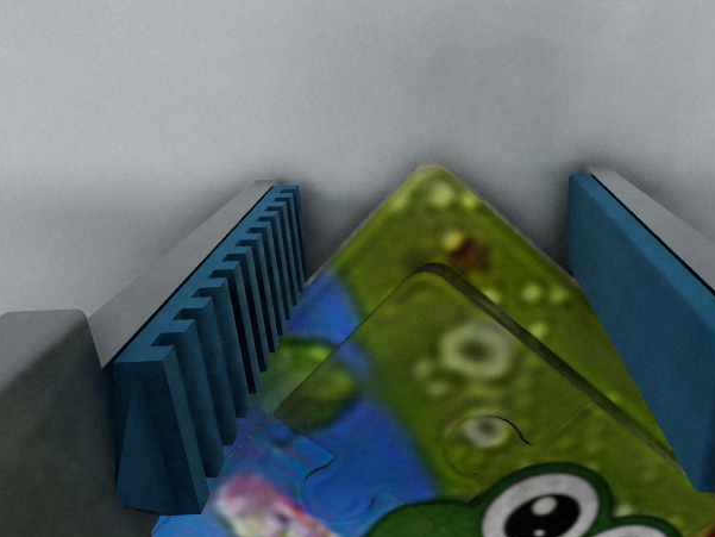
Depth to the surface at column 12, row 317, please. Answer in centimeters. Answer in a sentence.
The z-distance from the camera to the surface at column 12, row 317 is 4.3 centimeters.
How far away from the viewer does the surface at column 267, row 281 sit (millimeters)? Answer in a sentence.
In camera coordinates, the surface at column 267, row 281 has a depth of 71 millimeters.
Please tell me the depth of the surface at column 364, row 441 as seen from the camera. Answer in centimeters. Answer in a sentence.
Looking through the camera, the surface at column 364, row 441 is about 10.6 centimeters away.
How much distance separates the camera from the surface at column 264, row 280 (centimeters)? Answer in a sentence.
From where the picture was taken, the surface at column 264, row 280 is about 7.0 centimeters away.
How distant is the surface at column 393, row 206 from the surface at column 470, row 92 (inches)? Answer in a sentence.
The surface at column 470, row 92 and the surface at column 393, row 206 are 0.9 inches apart.
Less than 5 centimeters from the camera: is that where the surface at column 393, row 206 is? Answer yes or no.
no
